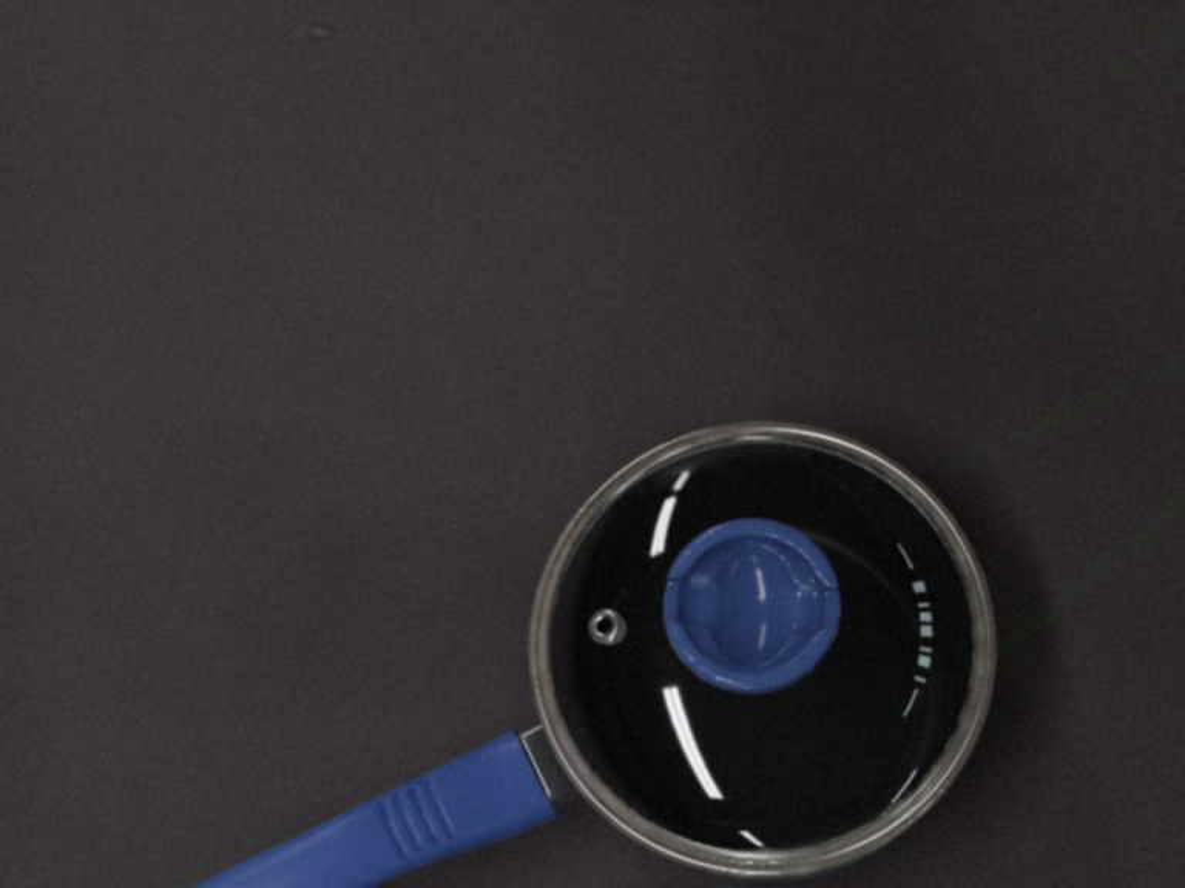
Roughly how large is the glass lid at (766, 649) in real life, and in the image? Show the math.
Physical span: about 17.0 cm
Edge pixels: (529, 649), (996, 649)
Apparent span = 996 - 529 = 467 px
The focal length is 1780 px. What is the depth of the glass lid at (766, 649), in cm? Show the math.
Depth = focal length * physical span / apparent span = 1780 * 17.0 / 467 = 64.8 cm
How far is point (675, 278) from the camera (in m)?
0.810
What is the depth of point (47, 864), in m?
0.757
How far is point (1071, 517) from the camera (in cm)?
74.7
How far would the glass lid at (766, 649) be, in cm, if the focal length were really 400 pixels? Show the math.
Depth = focal length * physical span / apparent span = 400 * 17.0 / 467 = 14.6 cm
